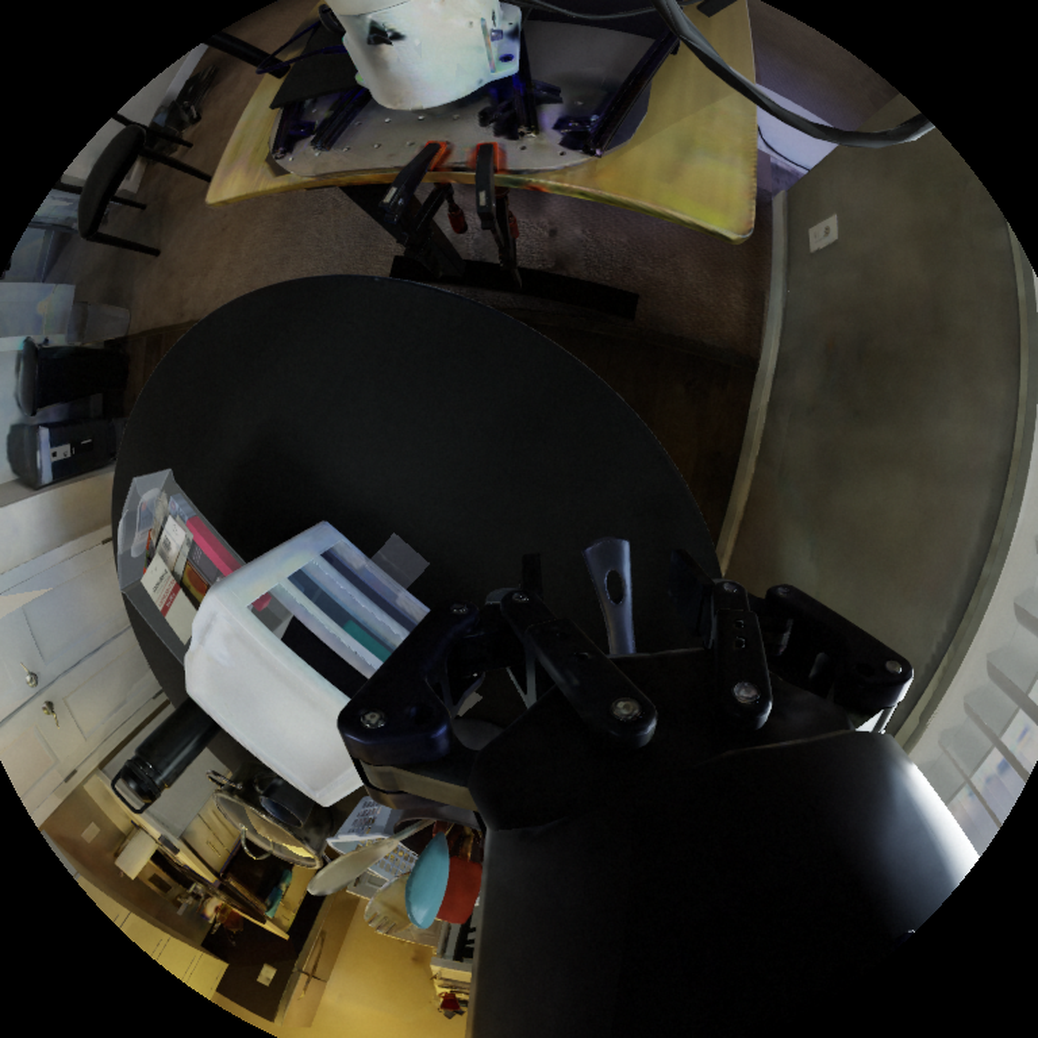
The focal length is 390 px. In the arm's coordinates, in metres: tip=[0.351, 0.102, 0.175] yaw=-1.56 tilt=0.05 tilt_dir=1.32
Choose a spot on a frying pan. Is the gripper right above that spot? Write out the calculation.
Frying pan: at (619, 631)
Spot straight below the gripper: (580, 482)
Error right in the image ~ 0.028 m
Error up in the image ~ -0.098 m
Image right, in the arm's axes = (cos(yaw), sin(yaw)) = (cos(-1.56), sin(-1.56)) = (0.011, -1.000)
Image up, in the arm's axes = (-sin(yaw), cos(yaw)) = (1.000, 0.011)
Move = error right * image right + error up * image up = 0.028 * (0.011, -1.000) + (-0.098) * (1.000, 0.011) = (-0.098, -0.029) m
Goal = tip + move = (0.351, 0.102) + (-0.098, -0.029) = (0.253, 0.073) m
Length of the move = sqrt((-0.098)**2 + (-0.029)**2) = 0.102 m
Lined up (within 0.02 m)? 0.102 >= 0.02, so no
